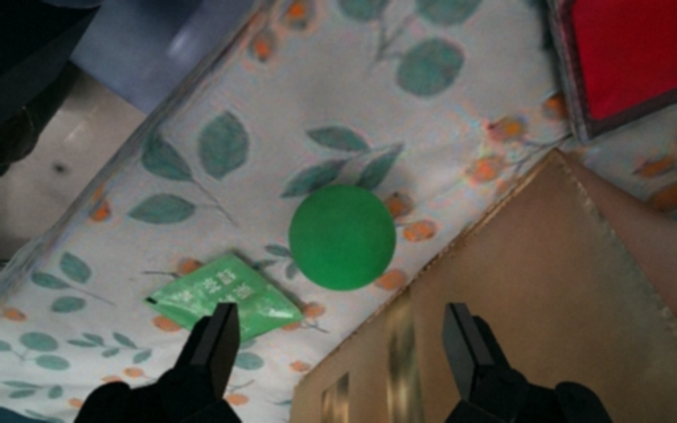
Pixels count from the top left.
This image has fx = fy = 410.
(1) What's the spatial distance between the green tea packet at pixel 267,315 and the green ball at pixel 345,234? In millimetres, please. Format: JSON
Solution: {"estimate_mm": 154}
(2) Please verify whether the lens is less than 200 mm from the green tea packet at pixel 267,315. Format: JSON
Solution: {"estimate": false}
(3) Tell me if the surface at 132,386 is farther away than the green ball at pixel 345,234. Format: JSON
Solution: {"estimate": true}
